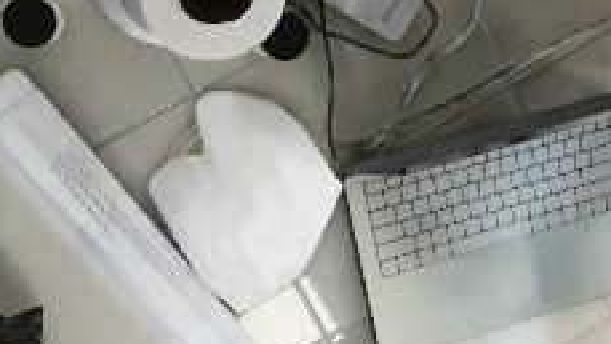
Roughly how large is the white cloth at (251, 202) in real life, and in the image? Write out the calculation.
True size ~ 18.8 cm
Endpoints: (200, 128), (300, 274)
Size in pixels = sqrt((300 - 200)**2 + (274 - 128)**2) = 177 px
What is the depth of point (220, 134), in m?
0.74
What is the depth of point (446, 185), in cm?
81.2
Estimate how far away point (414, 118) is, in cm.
79.7
